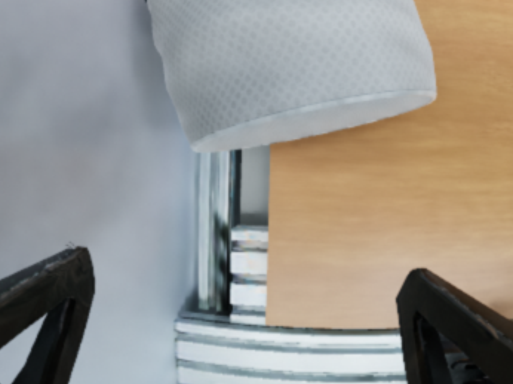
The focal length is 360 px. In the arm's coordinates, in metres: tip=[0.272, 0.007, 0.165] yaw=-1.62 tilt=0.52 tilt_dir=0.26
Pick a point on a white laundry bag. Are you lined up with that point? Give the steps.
White laundry bag: pixel (337, 55)
Where the gripper would land: (292, 215)
Offset right in the image ≈ 0.024 m
Offset up in the image ≈ 0.082 m
Image right, in the arm's axes = (cos(yaw), sin(yaw)) = (cos(-1.62), sin(-1.62)) = (-0.049, -0.999)
Image up, in the arm's axes = (-sin(yaw), cos(yaw)) = (0.999, -0.049)
Move = offset right * image right + offset up * image up = 0.024 * (-0.049, -0.999) + 0.082 * (0.999, -0.049) = (0.081, -0.028) m
Target = tip + move = (0.272, 0.007) + (0.081, -0.028) = (0.353, -0.021) m
Distance to move = sqrt(0.081^2 + (-0.028)^2) = 0.086 m
Lined up (within 0.02 m)? 0.086 >= 0.02, so no
